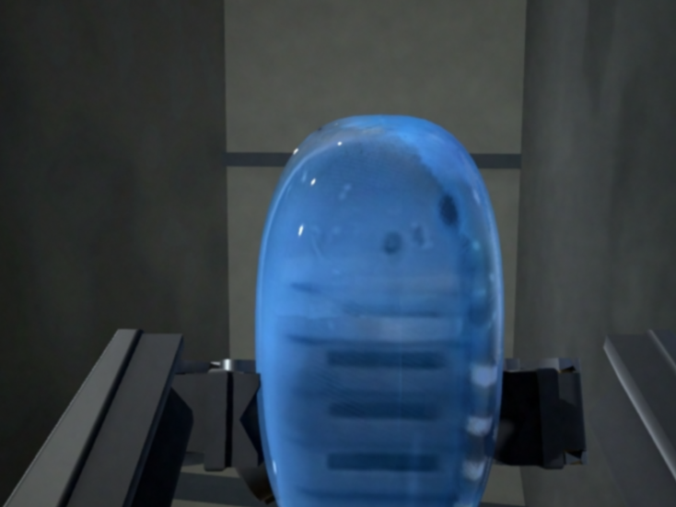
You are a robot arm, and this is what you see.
Input: Estimate how far from the lens the blue soap dish @ (410, 463) is.
Options: 31.3 centimetres | 3.6 centimetres | 15.2 centimetres | 7.4 centimetres
Output: 15.2 centimetres
Input: What is the distance between the point at (80, 421) and the blue soap dish @ (410, 463), measured point to point?
Options: 7.5 centimetres | 3.0 centimetres | 4.8 centimetres
Output: 7.5 centimetres
Input: need distance the point at (306, 394) to the point at (341, 493)
Options: 2.4 centimetres | 4.2 centimetres | 1.4 centimetres | 0.8 centimetres
Output: 2.4 centimetres
Input: Find the distance between the point at (161, 444) and the camera.
Options: 6.1 centimetres | 12.3 centimetres | 4.3 centimetres | 8.7 centimetres
Output: 12.3 centimetres
Input: Could you estimate how far the point at (180, 434) is from the camera?
Options: 64.6 centimetres | 12.9 centimetres | 22.1 centimetres | 37.8 centimetres
Output: 12.9 centimetres
